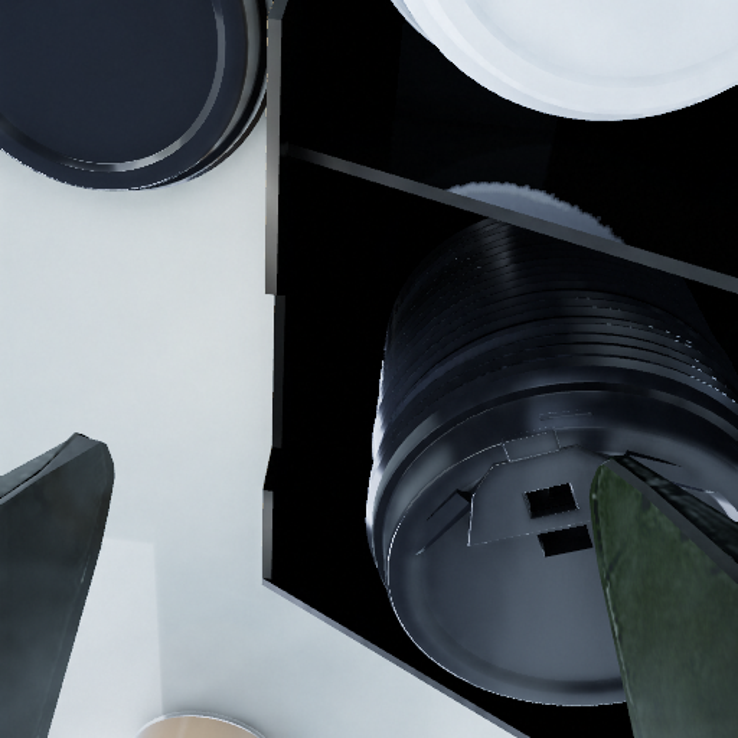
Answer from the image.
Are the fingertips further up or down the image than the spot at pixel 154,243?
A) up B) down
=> B)
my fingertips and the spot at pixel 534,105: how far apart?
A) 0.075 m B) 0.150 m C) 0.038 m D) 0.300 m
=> A)
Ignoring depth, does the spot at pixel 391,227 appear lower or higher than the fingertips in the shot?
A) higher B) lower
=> A)
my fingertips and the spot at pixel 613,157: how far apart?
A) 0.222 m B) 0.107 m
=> B)
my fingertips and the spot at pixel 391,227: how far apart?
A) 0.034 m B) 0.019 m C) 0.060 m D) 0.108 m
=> D)
